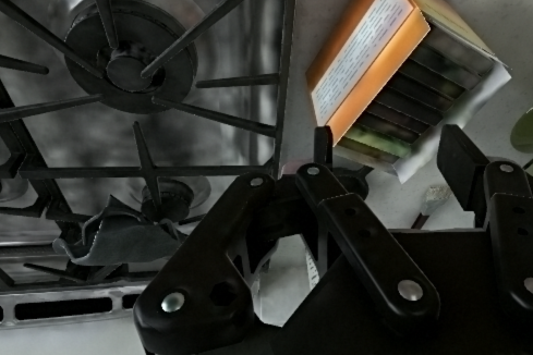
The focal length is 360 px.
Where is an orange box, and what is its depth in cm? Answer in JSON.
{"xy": [370, 34], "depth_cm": 29.8}
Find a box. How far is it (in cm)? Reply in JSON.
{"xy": [371, 149], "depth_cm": 33.5}
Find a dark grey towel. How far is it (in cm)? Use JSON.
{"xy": [126, 234], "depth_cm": 39.9}
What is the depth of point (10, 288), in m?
0.537
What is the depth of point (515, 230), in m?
0.087
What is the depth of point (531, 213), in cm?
9.3
